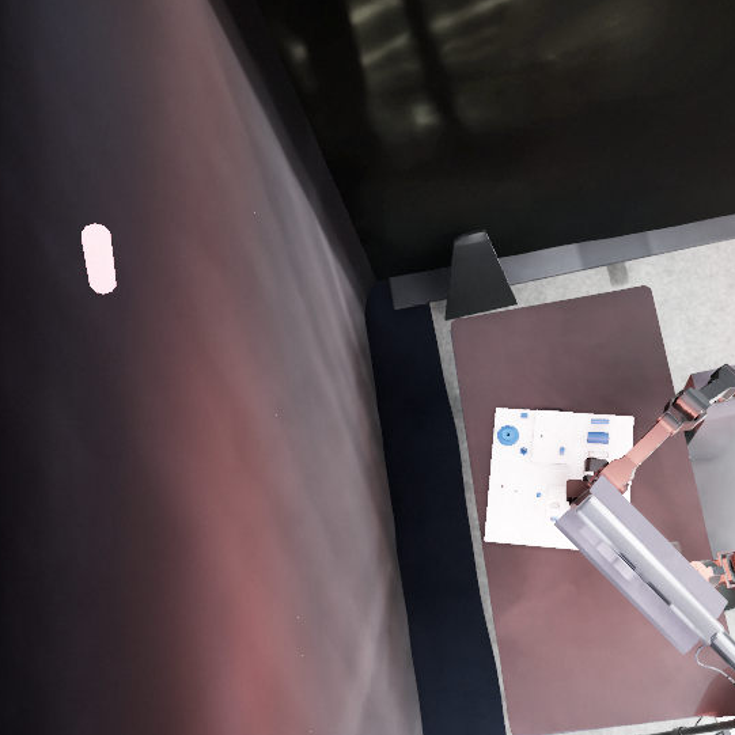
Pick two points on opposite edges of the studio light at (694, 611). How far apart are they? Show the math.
Real size ≈ 14.1 cm
Endpoints: (665, 637), (718, 592)
Size in the image = √((718 − 665)² + (637 − 592)²) = 70 px
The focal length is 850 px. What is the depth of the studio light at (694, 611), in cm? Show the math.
Distance = focal length × real size ÷ size in the image = 850 × 14.1 ÷ 70 = 171.2 cm
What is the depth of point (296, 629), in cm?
167.4
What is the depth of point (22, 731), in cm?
73.5
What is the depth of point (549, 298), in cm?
342.5
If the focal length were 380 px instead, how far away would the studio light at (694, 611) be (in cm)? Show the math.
Distance = focal length × real size ÷ size in the image = 380 × 14.1 ÷ 70 = 76.5 cm
